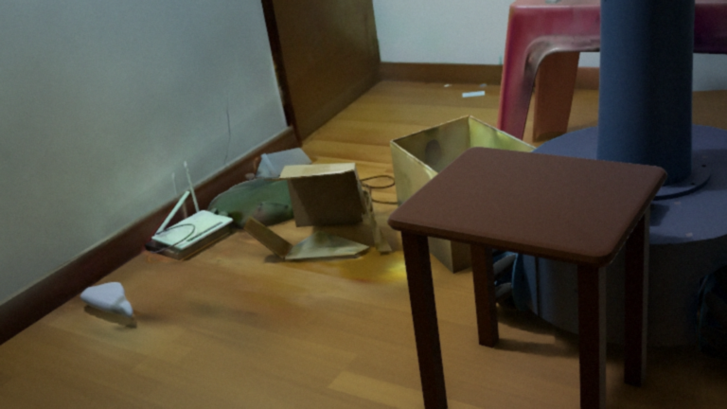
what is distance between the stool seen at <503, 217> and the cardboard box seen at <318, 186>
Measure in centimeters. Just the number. 97
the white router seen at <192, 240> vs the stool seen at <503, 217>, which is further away white router
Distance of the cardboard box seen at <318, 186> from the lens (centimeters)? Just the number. 207
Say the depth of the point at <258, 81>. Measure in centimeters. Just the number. 247
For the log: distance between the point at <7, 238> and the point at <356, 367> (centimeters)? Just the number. 90
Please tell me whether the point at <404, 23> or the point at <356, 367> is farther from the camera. point at <404, 23>
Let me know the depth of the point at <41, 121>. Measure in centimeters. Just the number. 184
